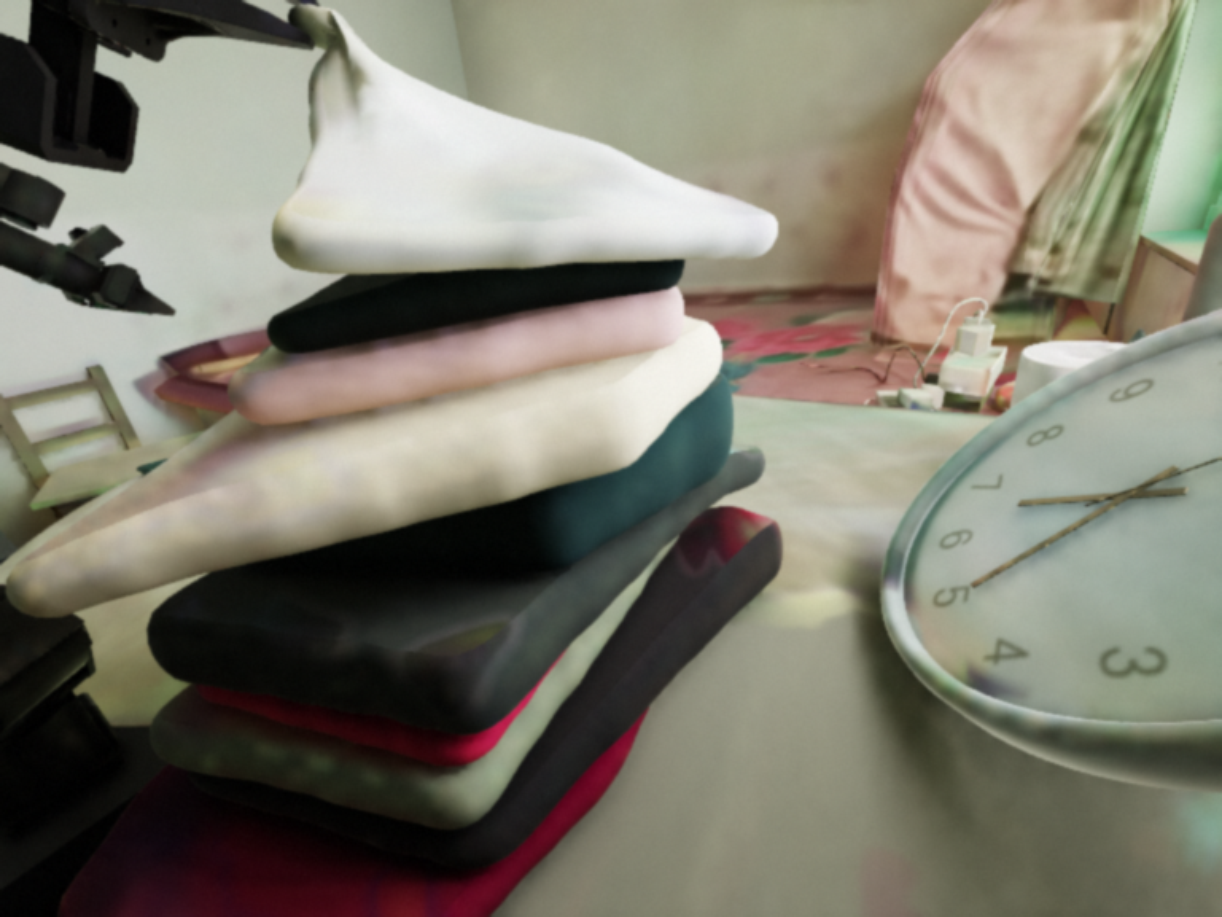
How wide do my fingers need to spread to hold the folded pale pink garment at x=311, y=382?
roughly 29 mm

what length is the folded pale pink garment at x=311, y=382
I'd put the folded pale pink garment at x=311, y=382 at 193 mm.

